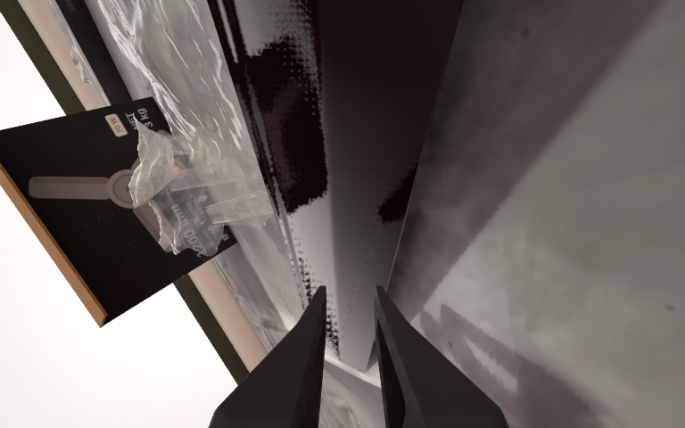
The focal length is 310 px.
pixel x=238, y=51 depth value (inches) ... 5
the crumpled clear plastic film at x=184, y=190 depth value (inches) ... 11
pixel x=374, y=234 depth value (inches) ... 5
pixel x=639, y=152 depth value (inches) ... 4
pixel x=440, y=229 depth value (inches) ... 6
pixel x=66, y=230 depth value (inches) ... 15
